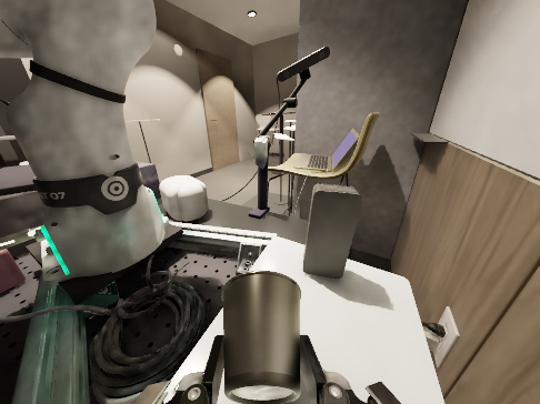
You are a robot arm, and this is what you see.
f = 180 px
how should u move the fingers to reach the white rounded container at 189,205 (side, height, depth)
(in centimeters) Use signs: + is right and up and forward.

-17.7, 9.6, 33.2

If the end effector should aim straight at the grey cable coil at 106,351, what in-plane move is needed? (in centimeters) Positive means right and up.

-17.3, -6.2

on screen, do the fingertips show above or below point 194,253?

below

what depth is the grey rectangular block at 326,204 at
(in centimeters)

21.1

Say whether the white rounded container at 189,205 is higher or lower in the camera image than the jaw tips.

higher

